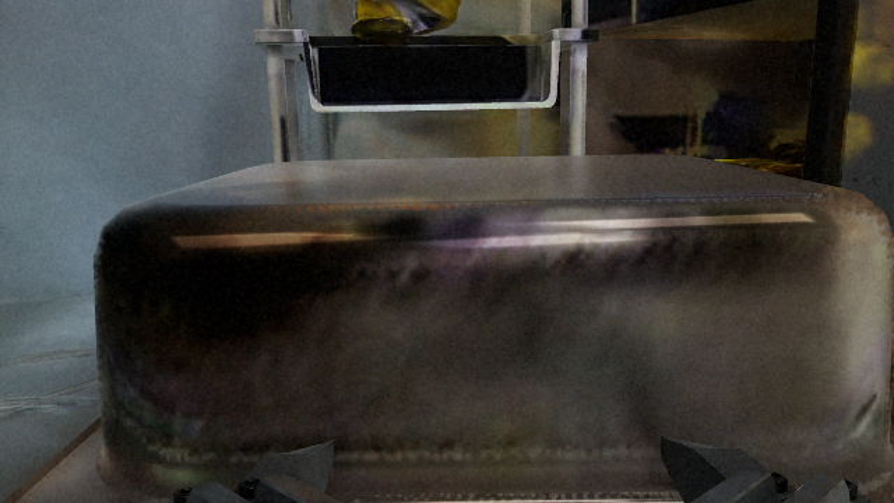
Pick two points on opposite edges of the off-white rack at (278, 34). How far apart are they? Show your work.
True size ≈ 29.7 cm
Edge pixels: (268, 81), (586, 81)
Size in the image = 586 - 268 = 318 px
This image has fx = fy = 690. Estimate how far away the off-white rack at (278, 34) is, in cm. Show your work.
Distance from the camera = focal length · true size / size in the image = 690 · 29.7 / 318 = 64.4 cm
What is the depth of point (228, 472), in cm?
22.3
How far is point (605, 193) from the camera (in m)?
0.240
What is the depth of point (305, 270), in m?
0.213
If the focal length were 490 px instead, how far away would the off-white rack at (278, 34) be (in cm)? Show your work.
Distance from the camera = focal length · true size / size in the image = 490 · 29.7 / 318 = 45.8 cm
